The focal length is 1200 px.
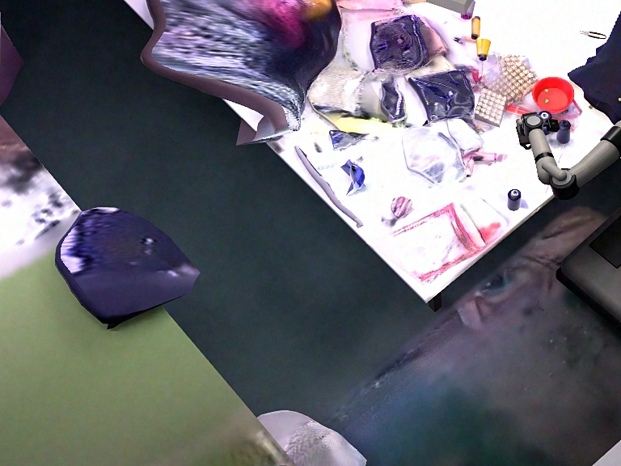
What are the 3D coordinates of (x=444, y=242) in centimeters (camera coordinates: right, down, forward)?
(48.4, 3.4, 432.8)

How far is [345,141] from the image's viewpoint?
4575 millimetres

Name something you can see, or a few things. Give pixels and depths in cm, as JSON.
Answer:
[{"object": "large flat packet", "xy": [425, 256], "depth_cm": 431.1}, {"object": "dark purple packet", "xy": [392, 51], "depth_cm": 472.1}]

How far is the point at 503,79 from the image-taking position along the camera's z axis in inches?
181.67

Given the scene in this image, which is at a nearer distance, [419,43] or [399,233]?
[399,233]

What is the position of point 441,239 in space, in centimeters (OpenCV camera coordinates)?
(47.3, 2.5, 433.4)

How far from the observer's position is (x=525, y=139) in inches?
164.96

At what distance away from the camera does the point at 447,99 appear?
4.56 metres

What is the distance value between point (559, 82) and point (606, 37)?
296mm

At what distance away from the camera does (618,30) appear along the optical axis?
4.61m

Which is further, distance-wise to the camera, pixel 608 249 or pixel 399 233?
pixel 608 249

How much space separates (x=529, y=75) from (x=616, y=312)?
0.98 meters

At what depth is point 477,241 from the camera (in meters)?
4.31

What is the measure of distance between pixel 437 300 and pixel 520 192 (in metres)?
0.77

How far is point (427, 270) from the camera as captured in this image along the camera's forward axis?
4.28 metres

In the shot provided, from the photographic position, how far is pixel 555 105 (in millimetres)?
4544

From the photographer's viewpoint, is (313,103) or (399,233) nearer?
(399,233)

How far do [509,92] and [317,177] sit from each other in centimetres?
81.6
